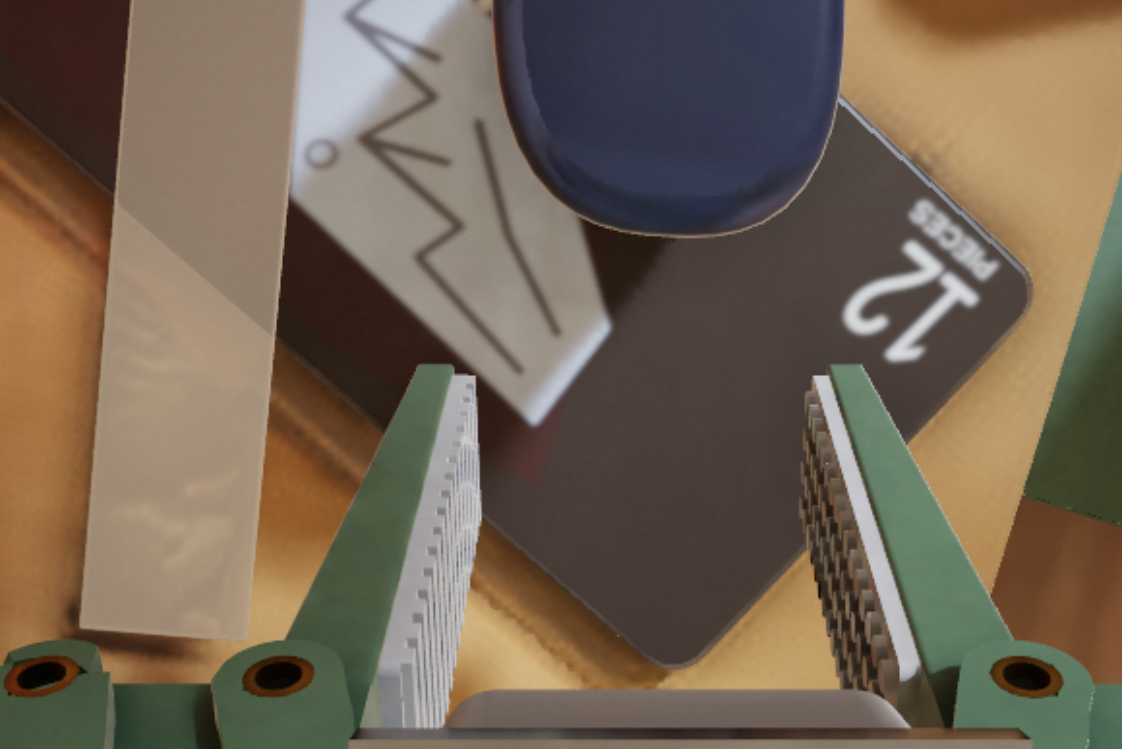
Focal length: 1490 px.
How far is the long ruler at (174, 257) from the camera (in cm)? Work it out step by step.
Physical size ~ 3.0 cm
Endpoints: (110, 252), (282, 266)
Apparent size = sqrt((282 - 110)**2 + (266 - 252)**2) = 173 px
Depth = focal length * physical size / apparent size = 1490 * 3.0 / 173 = 25.8 cm
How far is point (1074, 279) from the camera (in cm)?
27.8
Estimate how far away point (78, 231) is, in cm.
27.7
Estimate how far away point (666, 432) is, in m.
0.268
